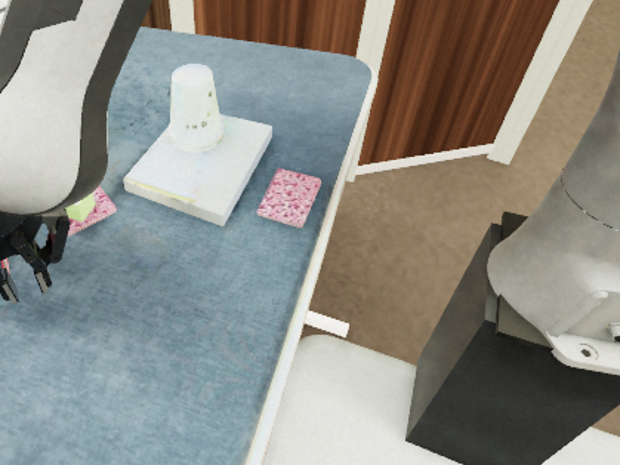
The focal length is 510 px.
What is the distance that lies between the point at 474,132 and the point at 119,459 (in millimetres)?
1573

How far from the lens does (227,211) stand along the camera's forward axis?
633 millimetres

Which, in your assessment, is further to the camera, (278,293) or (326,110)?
(326,110)

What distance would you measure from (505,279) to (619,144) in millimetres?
189

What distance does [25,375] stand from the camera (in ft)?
1.57

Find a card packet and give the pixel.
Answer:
(278, 200)

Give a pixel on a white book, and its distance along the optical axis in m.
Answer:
(169, 168), 0.664 m

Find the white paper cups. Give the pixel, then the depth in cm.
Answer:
[187,95], 62.7 cm

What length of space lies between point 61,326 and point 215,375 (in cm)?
17.8

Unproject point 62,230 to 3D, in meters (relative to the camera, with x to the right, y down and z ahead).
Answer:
(-0.240, 0.000, 0.447)

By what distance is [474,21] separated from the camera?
4.756 feet

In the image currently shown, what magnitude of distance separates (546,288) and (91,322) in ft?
1.49

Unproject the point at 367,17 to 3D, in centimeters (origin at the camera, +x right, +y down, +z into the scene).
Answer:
(12.1, -54.3, 133.2)

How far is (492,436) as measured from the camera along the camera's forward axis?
0.78 meters

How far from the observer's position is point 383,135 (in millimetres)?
1662

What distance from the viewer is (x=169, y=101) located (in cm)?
79.6

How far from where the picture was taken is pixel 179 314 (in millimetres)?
552

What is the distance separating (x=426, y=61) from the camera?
149.6 cm

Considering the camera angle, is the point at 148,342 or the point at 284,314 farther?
the point at 284,314

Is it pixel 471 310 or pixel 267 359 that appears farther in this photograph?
pixel 471 310
